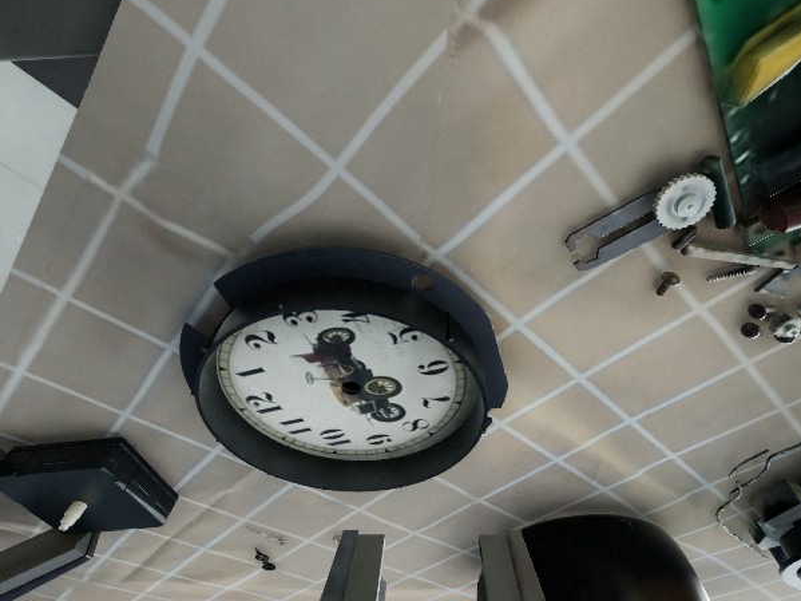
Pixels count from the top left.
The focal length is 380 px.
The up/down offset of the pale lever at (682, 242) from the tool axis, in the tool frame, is 88 mm up.
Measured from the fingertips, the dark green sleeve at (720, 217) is 131 mm away.
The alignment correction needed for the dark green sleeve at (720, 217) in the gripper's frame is 85 mm right and 96 mm up.
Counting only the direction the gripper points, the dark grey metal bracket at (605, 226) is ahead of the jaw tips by 29 mm.
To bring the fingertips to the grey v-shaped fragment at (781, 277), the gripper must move 118 mm right, 75 mm up and 36 mm forward.
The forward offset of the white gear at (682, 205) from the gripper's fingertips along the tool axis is 18 mm.
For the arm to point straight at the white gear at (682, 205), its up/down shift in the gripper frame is 100 mm up.
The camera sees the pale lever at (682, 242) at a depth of 117 mm.
